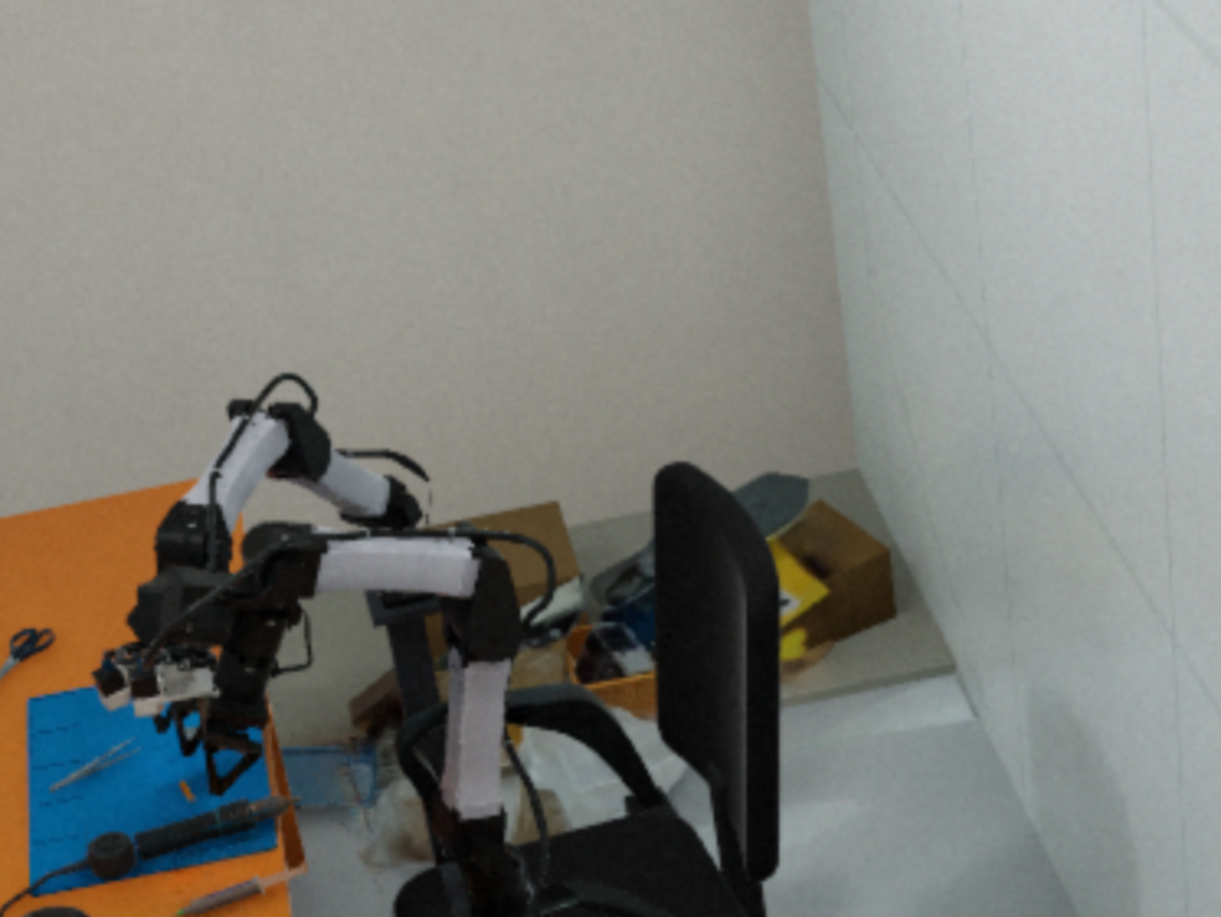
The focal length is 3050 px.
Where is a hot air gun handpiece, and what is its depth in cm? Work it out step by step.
Location: (204, 826)
Endpoints: (65, 866), (281, 813)
Apparent span = √((281 - 65)² + (866 - 813)²) = 222 px
Real span ≈ 26.3 cm
Depth = focal length · real span / apparent span = 3050 · 26.3 / 222 = 361.3 cm
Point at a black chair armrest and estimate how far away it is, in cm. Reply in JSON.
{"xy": [581, 892], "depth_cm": 359.0}
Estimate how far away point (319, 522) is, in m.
5.49
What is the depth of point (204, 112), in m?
5.08
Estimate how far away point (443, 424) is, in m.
5.42
